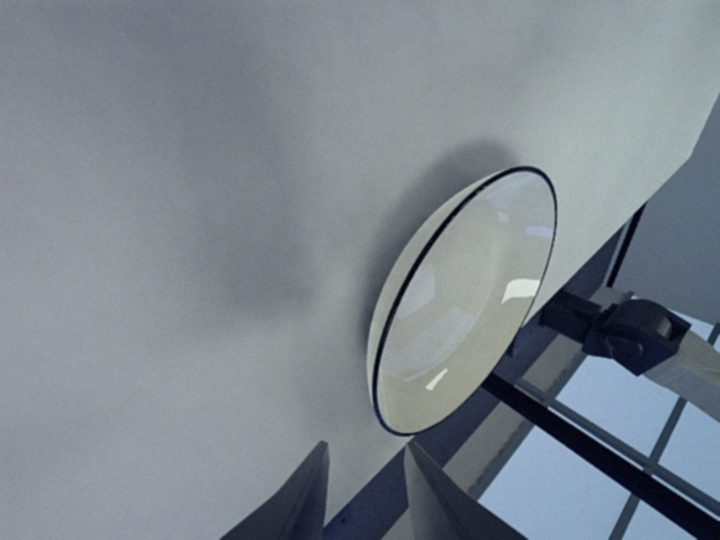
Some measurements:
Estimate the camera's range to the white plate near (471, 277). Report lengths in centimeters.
about 23.3 centimeters
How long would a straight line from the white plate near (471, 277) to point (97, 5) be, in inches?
about 8.7 inches
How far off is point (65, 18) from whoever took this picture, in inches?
about 2.9 inches
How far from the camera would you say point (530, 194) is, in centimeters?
about 20.7 centimeters
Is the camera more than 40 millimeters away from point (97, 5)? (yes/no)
yes
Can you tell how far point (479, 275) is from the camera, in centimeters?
about 24.0 centimeters
